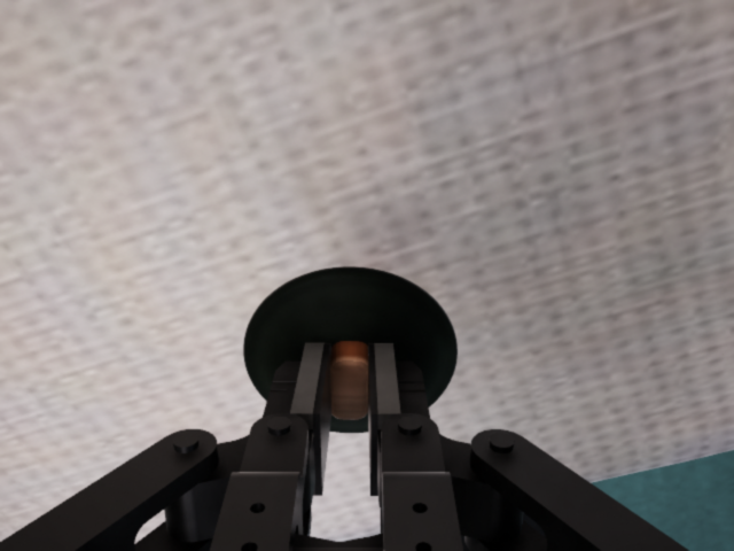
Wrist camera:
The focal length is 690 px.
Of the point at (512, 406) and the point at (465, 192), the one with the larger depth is the point at (512, 406).
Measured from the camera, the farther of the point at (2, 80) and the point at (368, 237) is the point at (368, 237).
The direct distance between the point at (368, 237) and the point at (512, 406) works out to 11.3 cm.
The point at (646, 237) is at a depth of 26.5 cm.
